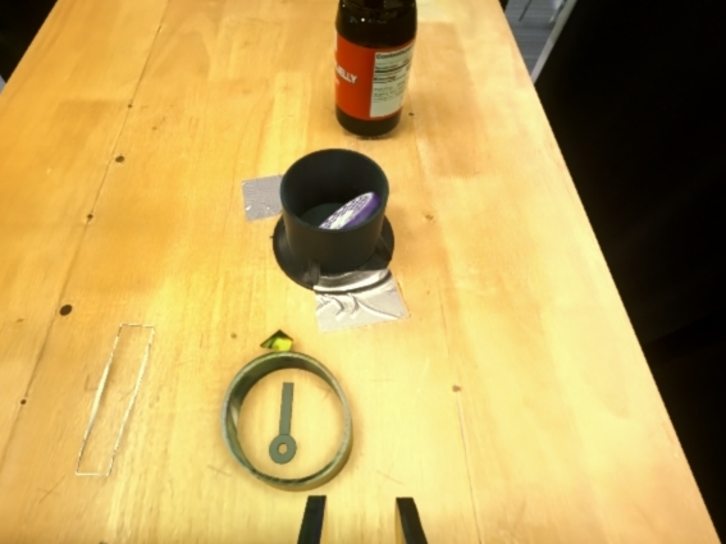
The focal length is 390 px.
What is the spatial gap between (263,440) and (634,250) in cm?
62.9

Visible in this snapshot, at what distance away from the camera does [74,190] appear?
1.144 feet

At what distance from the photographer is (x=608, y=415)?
0.281 metres

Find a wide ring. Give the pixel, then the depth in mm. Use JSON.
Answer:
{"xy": [320, 370], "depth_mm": 261}

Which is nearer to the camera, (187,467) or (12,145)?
(187,467)

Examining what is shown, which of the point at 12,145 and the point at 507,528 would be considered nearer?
the point at 507,528

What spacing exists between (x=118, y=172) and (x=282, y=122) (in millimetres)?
167

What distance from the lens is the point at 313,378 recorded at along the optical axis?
0.280 metres

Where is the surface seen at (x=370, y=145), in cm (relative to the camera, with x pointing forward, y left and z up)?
(39.8, -0.7, 13.0)

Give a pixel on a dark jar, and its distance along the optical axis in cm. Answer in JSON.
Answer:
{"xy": [361, 74], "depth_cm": 33.7}

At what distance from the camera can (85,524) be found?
228 millimetres

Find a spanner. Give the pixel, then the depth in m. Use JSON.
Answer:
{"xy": [288, 396], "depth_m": 0.270}

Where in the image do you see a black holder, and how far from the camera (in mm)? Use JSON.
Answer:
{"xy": [357, 270], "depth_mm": 315}

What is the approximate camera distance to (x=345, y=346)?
293 millimetres

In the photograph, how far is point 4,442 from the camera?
0.808 ft

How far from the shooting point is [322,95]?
431 millimetres

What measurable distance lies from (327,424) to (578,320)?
8.36 inches

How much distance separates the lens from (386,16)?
30.1 cm

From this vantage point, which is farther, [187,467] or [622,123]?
[622,123]

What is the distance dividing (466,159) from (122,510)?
39.7 cm

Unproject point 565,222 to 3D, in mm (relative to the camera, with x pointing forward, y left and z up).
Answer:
(364, -185, 46)
